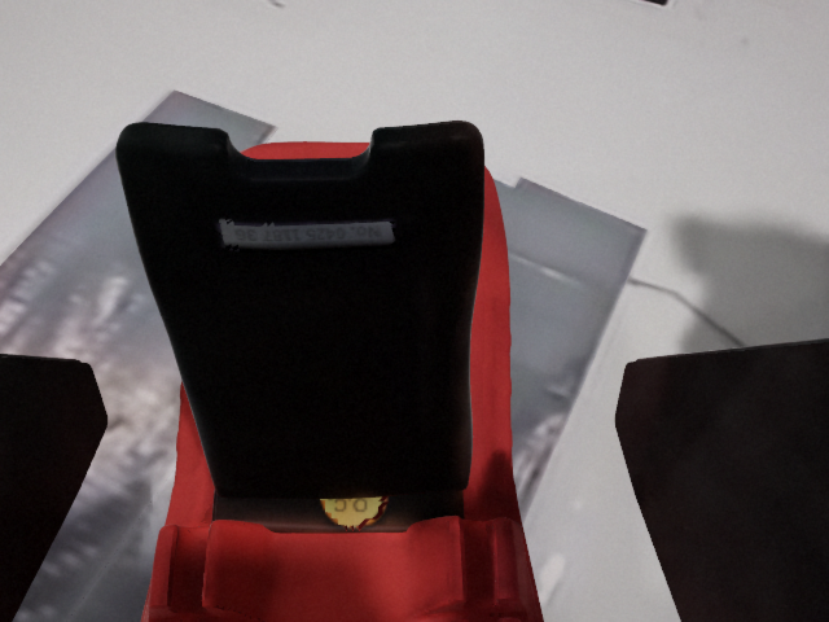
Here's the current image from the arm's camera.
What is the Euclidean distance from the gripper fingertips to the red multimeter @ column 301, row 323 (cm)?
~1.5 cm.

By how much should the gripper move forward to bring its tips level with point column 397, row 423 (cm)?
~1.5 cm.

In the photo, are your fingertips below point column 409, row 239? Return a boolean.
True.

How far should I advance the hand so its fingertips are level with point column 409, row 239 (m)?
~0.008 m.

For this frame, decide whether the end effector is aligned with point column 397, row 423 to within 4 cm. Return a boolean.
True

